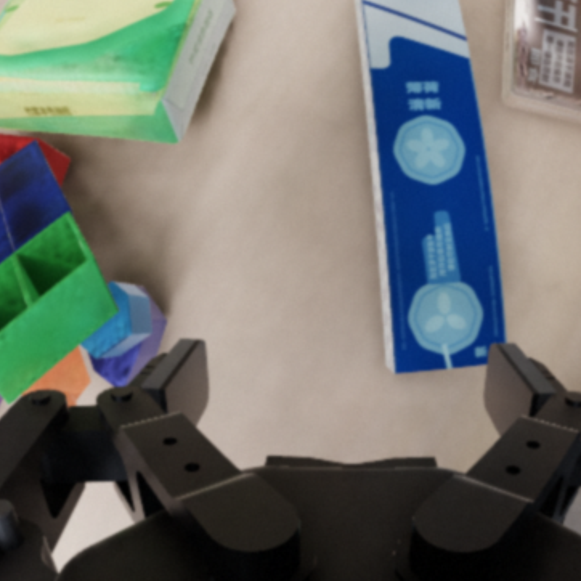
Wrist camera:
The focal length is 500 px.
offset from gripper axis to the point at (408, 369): Right 3 centimeters, then down 3 centimeters
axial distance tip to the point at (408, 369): 7 centimeters
